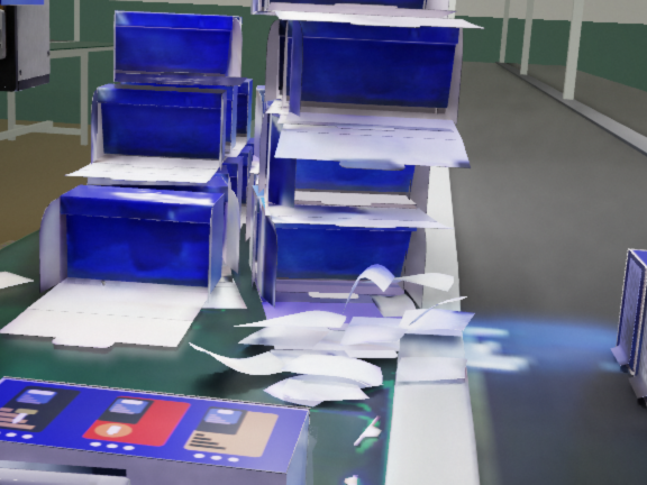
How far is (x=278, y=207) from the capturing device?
782 mm

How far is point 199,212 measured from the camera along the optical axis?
0.777 meters

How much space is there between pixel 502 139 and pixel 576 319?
1307 mm

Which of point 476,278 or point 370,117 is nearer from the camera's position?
point 370,117

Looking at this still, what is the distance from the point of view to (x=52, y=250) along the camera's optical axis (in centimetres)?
77.7

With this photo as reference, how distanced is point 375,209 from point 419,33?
0.143 metres

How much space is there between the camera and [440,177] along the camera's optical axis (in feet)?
4.798

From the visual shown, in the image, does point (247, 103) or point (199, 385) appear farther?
point (247, 103)

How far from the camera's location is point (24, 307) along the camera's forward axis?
2.420 ft

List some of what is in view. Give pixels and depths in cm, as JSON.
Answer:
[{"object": "wide paper slip", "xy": [347, 371], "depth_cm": 61.2}, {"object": "empty box", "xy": [188, 120], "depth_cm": 99.9}, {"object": "white slip", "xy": [318, 320], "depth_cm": 66.0}]

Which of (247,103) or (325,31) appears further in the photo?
(247,103)

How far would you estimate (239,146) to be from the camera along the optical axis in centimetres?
114.2

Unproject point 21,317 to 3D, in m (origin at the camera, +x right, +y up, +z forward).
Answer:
(-0.216, -0.054, 0.705)

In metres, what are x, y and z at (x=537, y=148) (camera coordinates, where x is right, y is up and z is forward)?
(0.414, 0.182, 1.946)

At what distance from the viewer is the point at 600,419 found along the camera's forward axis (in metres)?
0.599

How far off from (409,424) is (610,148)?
1.573 m

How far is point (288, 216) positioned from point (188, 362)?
14.7 cm

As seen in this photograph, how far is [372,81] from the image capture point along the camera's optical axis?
0.779 m
